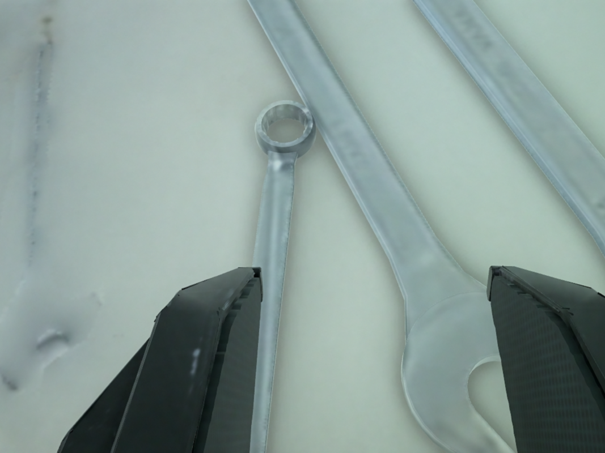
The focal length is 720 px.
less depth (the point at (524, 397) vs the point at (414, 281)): The point at (524, 397)
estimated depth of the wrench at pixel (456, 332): 0.181 m
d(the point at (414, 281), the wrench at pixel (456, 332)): 0.017 m
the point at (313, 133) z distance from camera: 0.211 m
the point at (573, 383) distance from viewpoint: 0.074 m
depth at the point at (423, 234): 0.194 m
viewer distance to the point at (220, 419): 0.073 m
